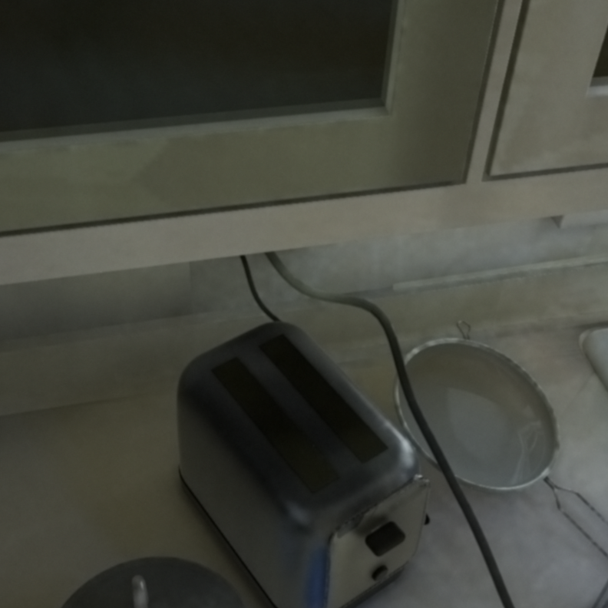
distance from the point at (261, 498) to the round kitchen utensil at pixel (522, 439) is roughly three hundred eighty-five millimetres
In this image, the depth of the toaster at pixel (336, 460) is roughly seven hundred eighty-one millimetres.
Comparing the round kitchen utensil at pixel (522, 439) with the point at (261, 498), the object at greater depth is the round kitchen utensil at pixel (522, 439).
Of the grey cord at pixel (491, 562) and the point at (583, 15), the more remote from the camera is the grey cord at pixel (491, 562).
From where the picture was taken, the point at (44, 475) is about nine hundred seventy-three millimetres away.
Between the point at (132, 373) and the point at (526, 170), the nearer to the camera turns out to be the point at (526, 170).
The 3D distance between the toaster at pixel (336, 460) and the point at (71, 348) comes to three hundred seventy-five millimetres.
